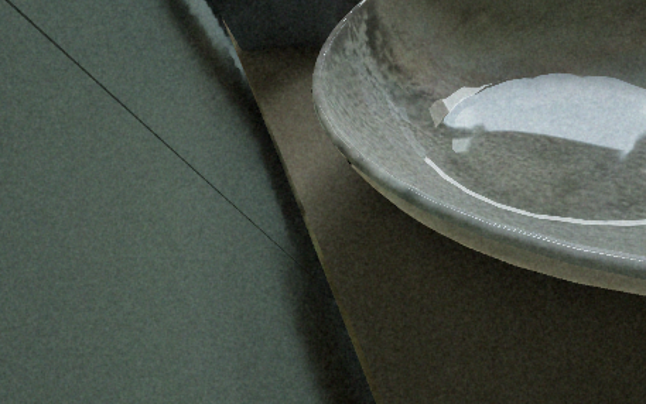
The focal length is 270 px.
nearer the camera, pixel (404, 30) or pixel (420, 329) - Pixel (420, 329)
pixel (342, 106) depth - 84 mm
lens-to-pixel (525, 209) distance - 74 mm
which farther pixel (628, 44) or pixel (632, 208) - Pixel (628, 44)
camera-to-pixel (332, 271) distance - 98 mm
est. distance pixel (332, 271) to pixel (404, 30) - 103 mm
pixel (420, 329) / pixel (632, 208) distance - 66 mm
